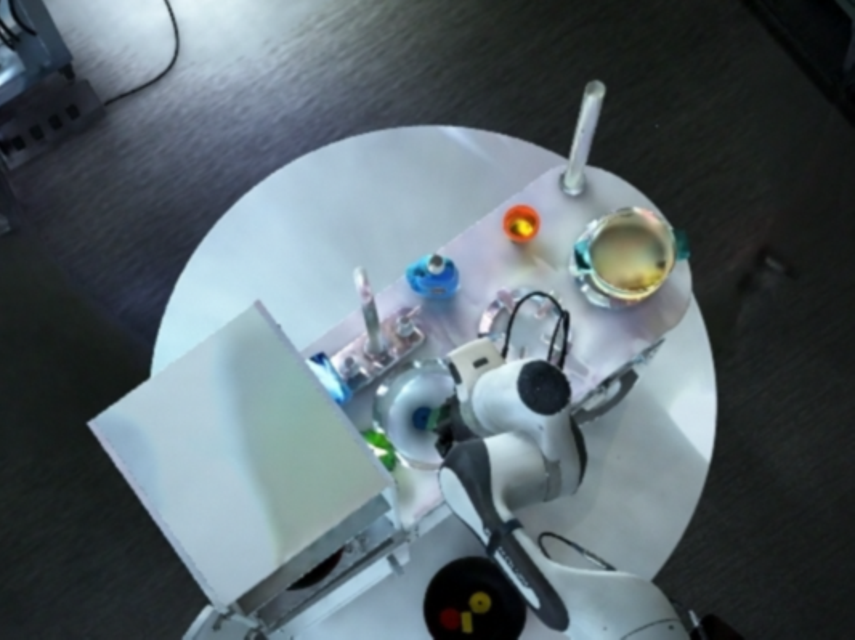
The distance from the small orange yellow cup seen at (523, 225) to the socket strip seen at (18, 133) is 6 feet.
